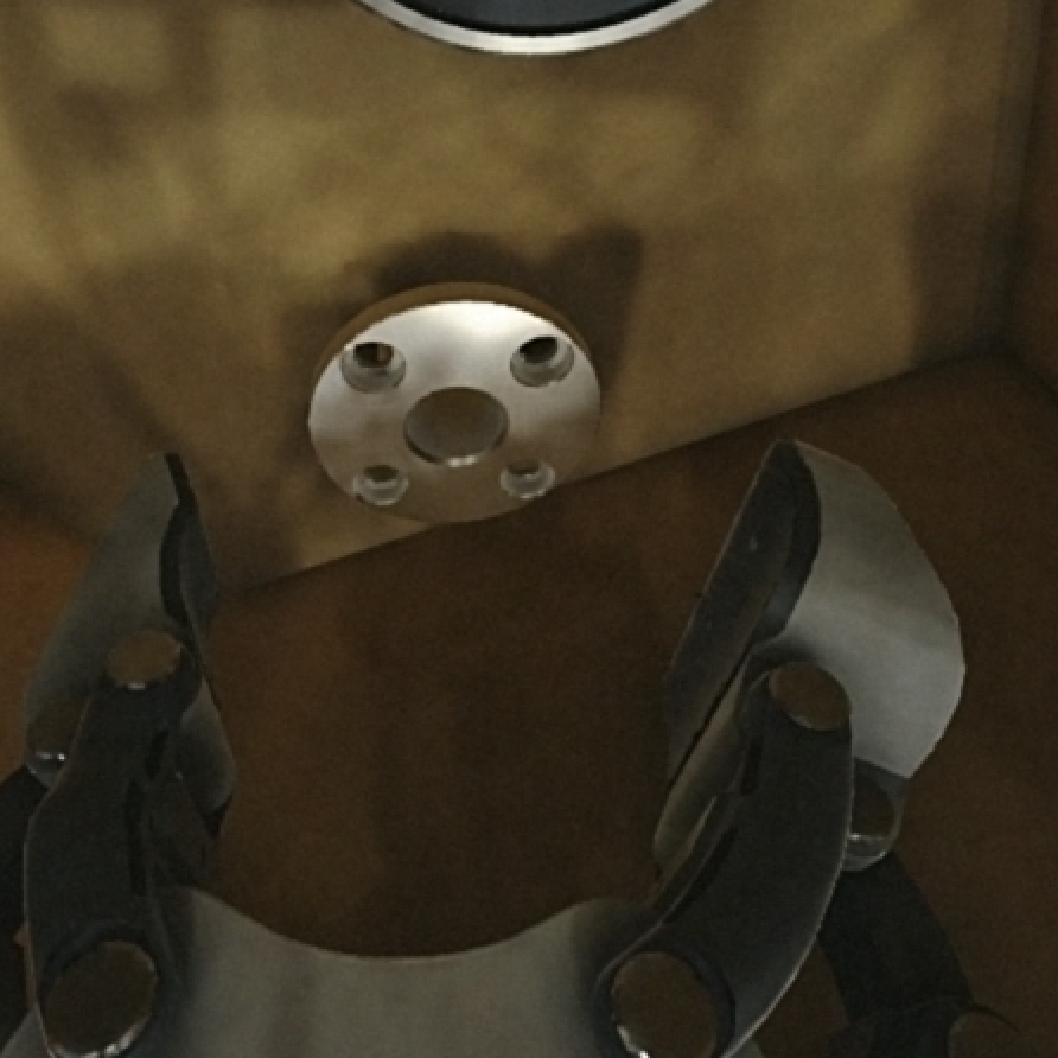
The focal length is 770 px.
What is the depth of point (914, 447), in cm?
16.5
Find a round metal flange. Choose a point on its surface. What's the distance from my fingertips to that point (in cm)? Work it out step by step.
Where the fingertips would meet: pixel (474, 471), depth ≈ 13.2 cm
Round metal flange: pixel (440, 437), depth ≈ 15.5 cm
Ahead = object depth - fingertip depth = 15.5 - 13.2 = 2.3 cm
Right of the fingertips ≈ -0.6 cm
Down from the fingertips ≈ -0.8 cm
Straight-line distance = sqrt(ahead^2 + right^2 + down^2) = sqrt(2.3^2 + (-0.6)^2 + (-0.8)^2) = 2.5 cm
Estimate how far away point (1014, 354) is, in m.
0.169
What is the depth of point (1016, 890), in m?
0.113
